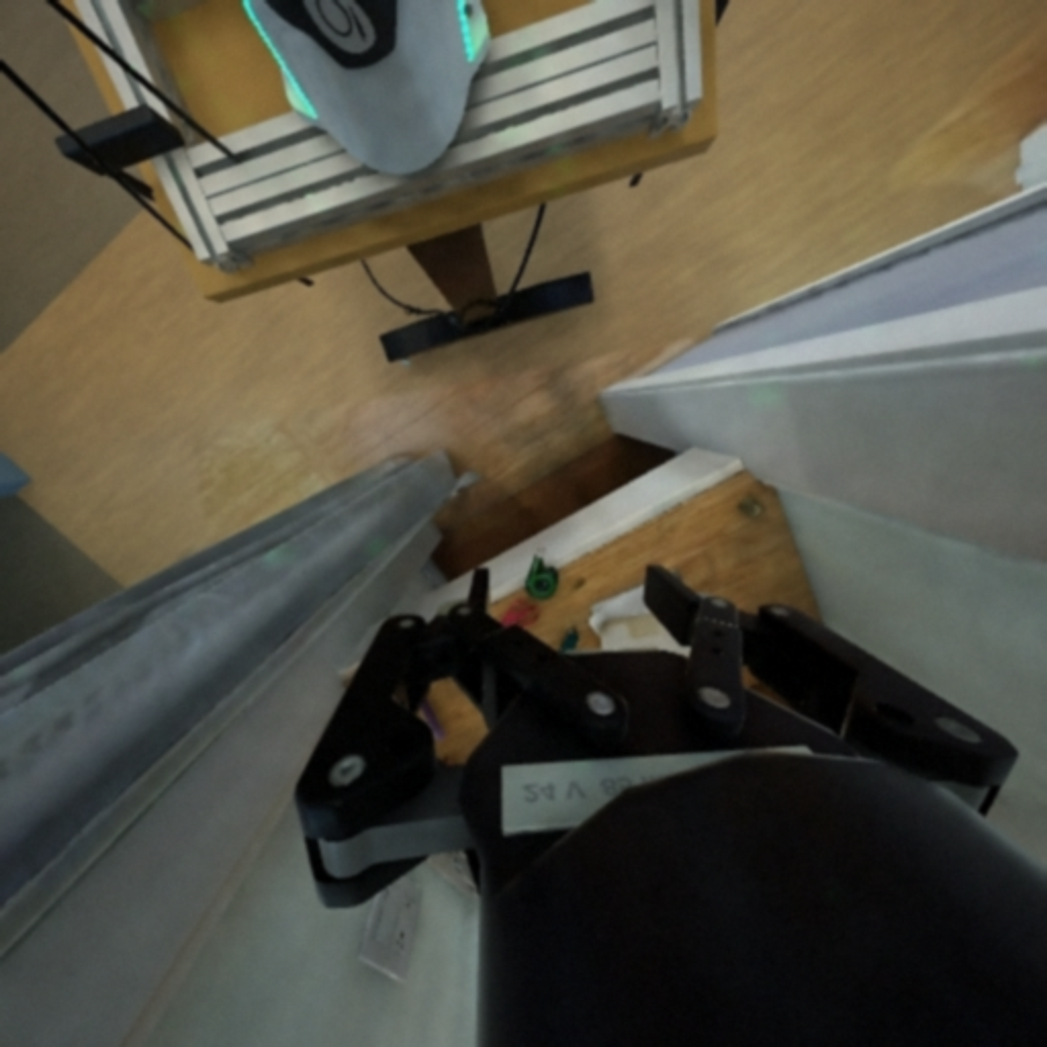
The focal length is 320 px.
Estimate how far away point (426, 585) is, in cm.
121.0
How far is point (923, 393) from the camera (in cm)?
20.6
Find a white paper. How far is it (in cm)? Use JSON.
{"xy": [612, 606], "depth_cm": 51.2}
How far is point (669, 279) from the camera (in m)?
0.975
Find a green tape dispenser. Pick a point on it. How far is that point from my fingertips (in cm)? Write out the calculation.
Where the fingertips would meet: at (566, 579), depth ≈ 17.1 cm
Green tape dispenser: at (534, 579), depth ≈ 48.4 cm
Ahead = object depth - fingertip depth = 48.4 - 17.1 = 31.3 cm
Right of the fingertips ≈ -0.5 cm
Down from the fingertips ≈ 5.7 cm
Total distance = √(ahead² + right² + down²) = √(31.3² + (-0.5)² + 5.7²) = 31.8 cm
